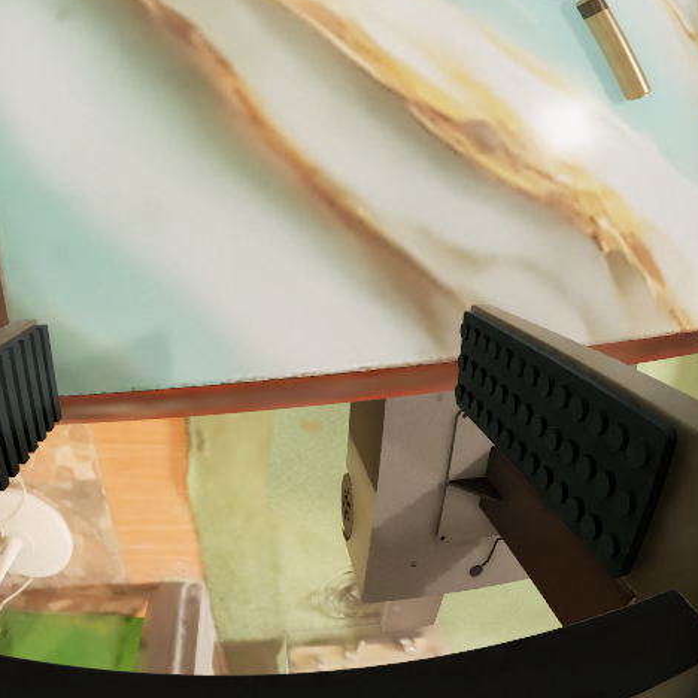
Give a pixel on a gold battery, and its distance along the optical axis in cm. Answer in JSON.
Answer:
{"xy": [618, 61], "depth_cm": 17.1}

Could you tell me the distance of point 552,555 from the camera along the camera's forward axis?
592 millimetres

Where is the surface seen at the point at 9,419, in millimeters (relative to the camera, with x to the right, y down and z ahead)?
(-52, 11, 64)

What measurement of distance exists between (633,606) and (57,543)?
1.286 metres

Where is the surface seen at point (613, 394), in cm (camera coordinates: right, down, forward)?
(3.1, 0.5, 5.3)

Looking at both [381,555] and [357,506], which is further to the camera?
[357,506]

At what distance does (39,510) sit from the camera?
963mm

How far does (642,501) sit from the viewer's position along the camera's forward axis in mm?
46

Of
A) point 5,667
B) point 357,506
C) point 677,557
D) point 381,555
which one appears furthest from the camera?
point 357,506

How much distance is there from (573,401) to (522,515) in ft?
2.304

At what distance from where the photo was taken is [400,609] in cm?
122.4

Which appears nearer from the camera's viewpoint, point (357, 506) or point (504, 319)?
point (504, 319)

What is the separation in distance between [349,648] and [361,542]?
0.545 metres

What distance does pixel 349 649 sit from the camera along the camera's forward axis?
117.8cm

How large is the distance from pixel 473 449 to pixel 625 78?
67.7cm

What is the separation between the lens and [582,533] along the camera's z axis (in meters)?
0.055

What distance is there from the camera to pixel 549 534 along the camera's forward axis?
1.985ft

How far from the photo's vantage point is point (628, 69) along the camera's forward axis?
17.0 cm
